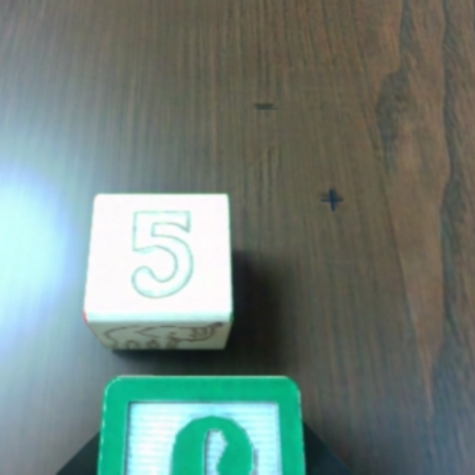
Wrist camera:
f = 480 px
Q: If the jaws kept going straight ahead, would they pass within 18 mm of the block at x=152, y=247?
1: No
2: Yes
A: 1
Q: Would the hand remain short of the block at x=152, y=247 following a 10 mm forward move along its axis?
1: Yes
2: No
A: 1
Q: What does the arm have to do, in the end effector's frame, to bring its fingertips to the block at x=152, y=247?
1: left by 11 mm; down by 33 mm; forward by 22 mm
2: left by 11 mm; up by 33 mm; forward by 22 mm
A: 2
